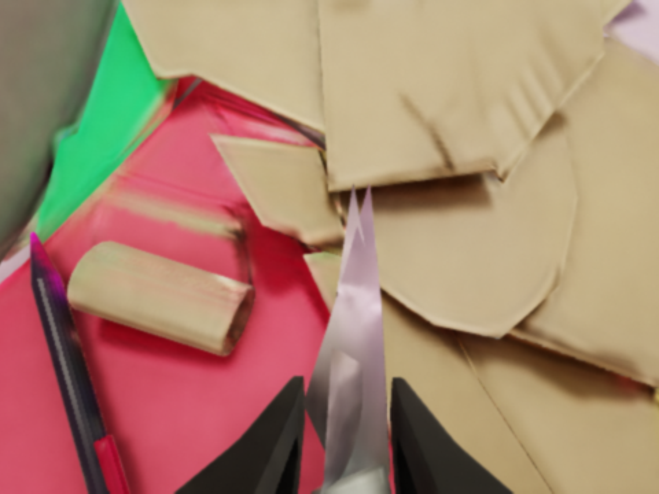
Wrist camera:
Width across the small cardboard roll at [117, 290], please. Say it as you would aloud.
Thirty-three millimetres
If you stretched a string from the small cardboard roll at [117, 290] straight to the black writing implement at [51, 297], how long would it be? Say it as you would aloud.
Thirty-four millimetres
